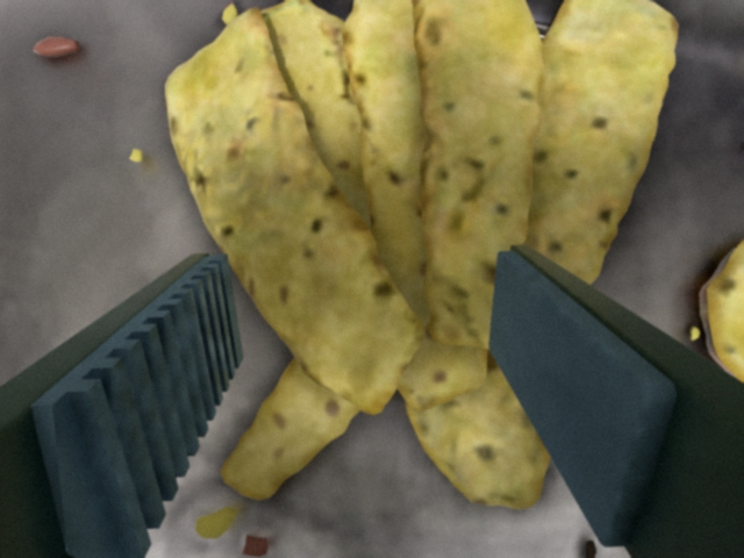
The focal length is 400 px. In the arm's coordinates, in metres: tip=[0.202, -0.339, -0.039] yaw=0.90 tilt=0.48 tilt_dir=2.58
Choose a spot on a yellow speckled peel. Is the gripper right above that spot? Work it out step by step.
Yellow speckled peel: pixel (359, 340)
Going straight down, the gripper lands at: (372, 311)
Offset right in the picture ≈ -0.005 m
Offset up in the picture ≈ -0.009 m
Picture right, in the arm's axes = (cos(yaw), sin(yaw)) = (cos(0.90), sin(0.90)) = (0.622, 0.783)
Picture up, in the arm's axes = (-sin(yaw), cos(yaw)) = (-0.783, 0.622)
Move = offset right * picture right + offset up * picture up = -0.005 * (0.622, 0.783) + (-0.009) * (-0.783, 0.622) = (0.004, -0.010) m
Goal = tip + move = (0.202, -0.339) + (0.004, -0.010) = (0.206, -0.349) m
Distance to move = sqrt(0.004^2 + (-0.010)^2) = 0.011 m
Lined up (within 0.02 m)? 0.011 < 0.02, so yes
